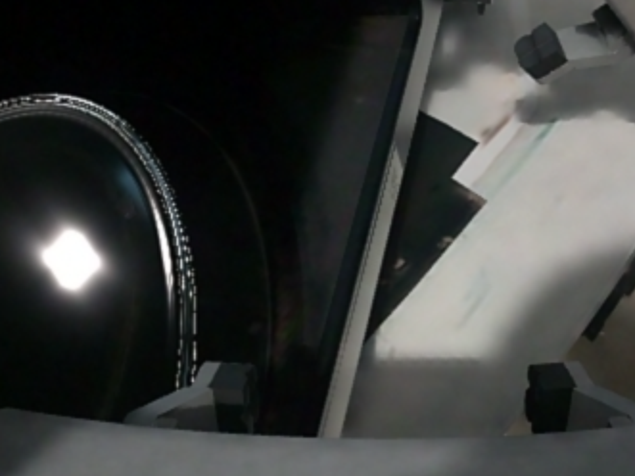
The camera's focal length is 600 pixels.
How far into the scene is the clear glass plate near (52, 240), counting from the camera in centimetres? 29.8 cm.
How far into the scene is the spot at pixel (564, 344), counting from the camera in centimetres? 25.3 cm.
How far into the scene is the spot at pixel (273, 50), counting from the camera in centimetres? 30.8 cm.
